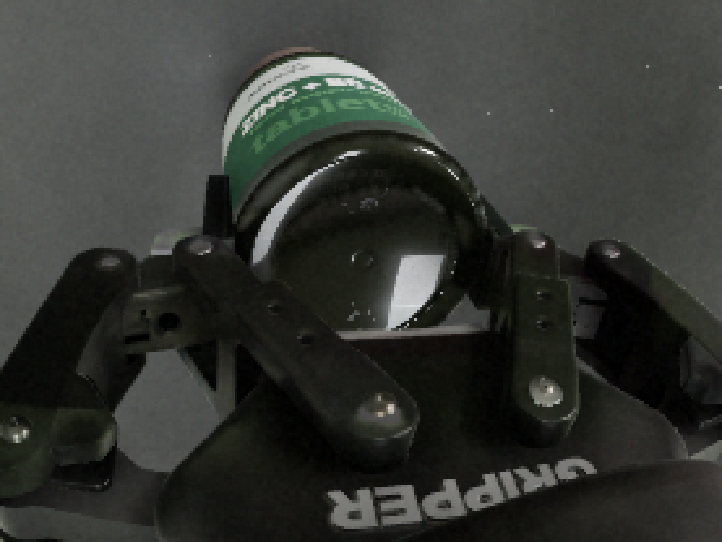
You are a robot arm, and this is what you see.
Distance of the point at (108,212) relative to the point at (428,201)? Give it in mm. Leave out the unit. 163
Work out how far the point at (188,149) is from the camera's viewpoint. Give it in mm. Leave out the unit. 232
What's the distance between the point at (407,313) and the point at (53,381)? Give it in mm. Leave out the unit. 92
